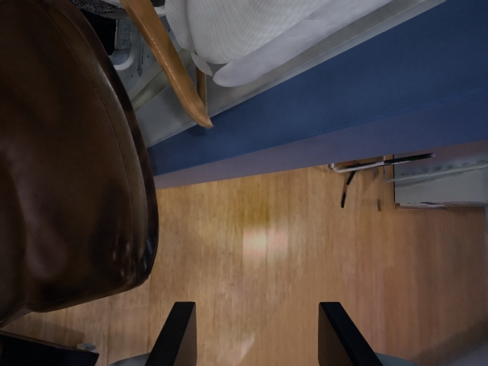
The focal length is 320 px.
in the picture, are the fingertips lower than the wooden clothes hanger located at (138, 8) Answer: yes
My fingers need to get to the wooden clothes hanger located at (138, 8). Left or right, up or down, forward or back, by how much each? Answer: 10.6 centimeters left / 20.1 centimeters up / 21.8 centimeters forward
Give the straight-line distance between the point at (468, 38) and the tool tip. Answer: 18.8 centimeters
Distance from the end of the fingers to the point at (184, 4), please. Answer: 21.2 centimeters
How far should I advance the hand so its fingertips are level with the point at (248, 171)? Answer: 39.5 centimeters
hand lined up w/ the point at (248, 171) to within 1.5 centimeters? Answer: no
